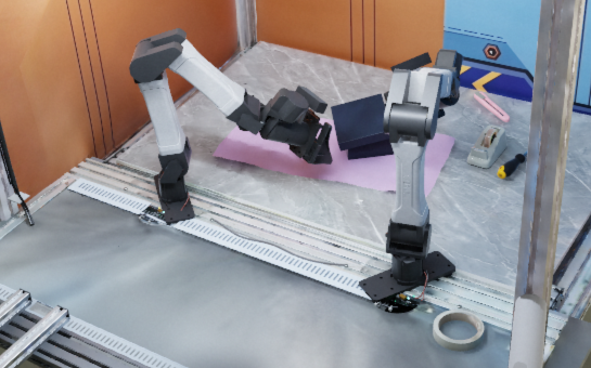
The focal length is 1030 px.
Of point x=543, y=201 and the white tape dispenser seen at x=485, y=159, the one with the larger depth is the white tape dispenser seen at x=485, y=159.
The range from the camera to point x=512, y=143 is 2.55 m.
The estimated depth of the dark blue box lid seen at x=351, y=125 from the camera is 2.49 m.
